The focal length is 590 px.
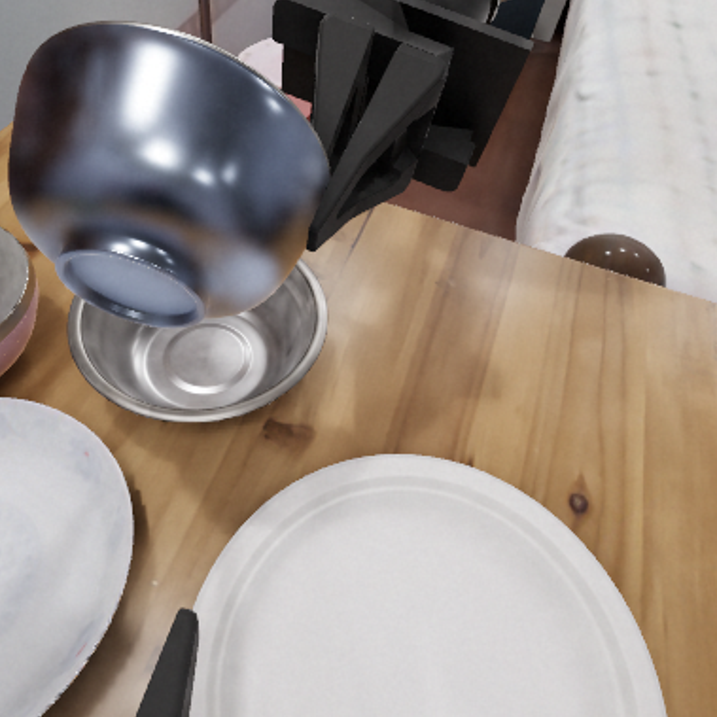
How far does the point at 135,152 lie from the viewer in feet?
0.524

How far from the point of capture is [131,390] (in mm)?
367

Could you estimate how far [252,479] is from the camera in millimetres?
357

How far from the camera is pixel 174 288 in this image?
0.194m

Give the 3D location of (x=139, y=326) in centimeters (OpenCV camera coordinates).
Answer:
(-15.1, -2.3, 40.0)

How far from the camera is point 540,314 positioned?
0.464 m

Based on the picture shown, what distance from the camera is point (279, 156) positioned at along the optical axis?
0.594ft

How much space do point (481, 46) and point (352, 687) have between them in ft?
0.978

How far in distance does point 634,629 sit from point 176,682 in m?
0.294

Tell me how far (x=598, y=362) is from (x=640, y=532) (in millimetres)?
126

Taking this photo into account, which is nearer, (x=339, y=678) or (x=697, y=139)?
(x=339, y=678)

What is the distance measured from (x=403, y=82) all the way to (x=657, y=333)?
1.125 ft

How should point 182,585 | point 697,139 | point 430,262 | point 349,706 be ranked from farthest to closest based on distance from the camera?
point 697,139
point 430,262
point 182,585
point 349,706

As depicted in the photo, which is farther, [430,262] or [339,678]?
[430,262]

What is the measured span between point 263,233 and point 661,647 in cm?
31.2

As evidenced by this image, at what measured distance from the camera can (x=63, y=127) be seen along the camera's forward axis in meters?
0.161

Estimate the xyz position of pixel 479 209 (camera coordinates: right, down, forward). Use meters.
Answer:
(0.322, -0.407, 1.597)

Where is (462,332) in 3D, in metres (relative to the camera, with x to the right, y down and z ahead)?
(0.076, -0.021, 0.444)

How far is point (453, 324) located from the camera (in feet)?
1.466

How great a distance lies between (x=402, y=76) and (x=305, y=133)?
0.166ft

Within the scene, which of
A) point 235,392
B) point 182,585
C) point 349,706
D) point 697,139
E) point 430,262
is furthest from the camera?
point 697,139

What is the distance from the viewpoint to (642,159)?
0.906m

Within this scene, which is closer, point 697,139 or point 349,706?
point 349,706
